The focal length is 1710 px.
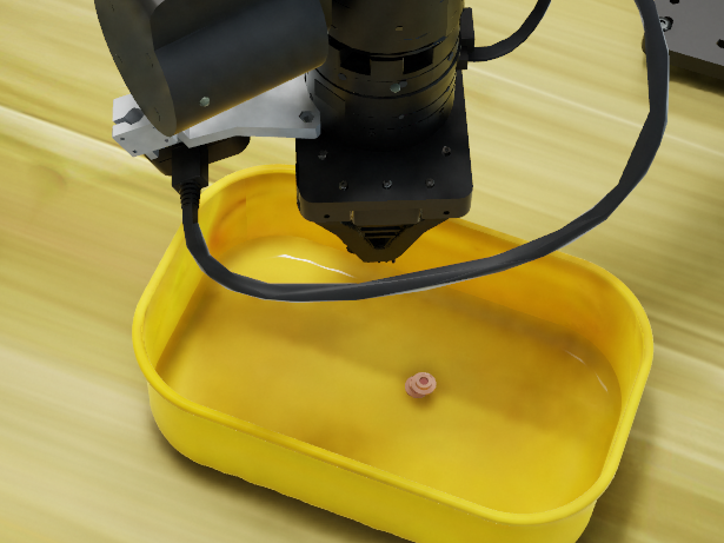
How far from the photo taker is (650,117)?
1.709ft

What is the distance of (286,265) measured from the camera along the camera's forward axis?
0.820 metres

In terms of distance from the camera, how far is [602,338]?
784 millimetres

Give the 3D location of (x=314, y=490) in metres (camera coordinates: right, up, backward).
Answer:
(-0.020, -0.094, -0.735)

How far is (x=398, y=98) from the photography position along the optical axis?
0.617 meters

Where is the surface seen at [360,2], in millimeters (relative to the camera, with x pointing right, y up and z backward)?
(0, 91, -576)

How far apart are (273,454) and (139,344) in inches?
2.89

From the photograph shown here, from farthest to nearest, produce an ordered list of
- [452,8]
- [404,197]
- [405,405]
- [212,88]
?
[405,405], [404,197], [452,8], [212,88]

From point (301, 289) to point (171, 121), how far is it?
8.2cm

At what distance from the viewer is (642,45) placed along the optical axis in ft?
2.916

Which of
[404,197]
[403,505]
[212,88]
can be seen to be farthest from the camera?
[403,505]

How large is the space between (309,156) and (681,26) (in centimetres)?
31.8

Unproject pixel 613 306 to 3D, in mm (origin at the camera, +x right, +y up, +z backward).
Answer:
(113, -16, -760)

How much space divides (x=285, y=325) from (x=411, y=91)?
0.213 metres

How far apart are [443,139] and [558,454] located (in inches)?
7.45

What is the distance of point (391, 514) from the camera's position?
2.380 ft

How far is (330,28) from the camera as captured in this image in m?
0.597

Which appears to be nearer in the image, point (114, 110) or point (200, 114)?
point (200, 114)

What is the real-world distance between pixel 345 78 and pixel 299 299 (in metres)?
0.081

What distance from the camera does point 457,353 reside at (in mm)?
797

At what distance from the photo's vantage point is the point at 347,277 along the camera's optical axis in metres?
0.818

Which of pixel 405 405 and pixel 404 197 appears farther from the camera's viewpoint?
pixel 405 405

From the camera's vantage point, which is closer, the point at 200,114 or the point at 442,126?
the point at 200,114
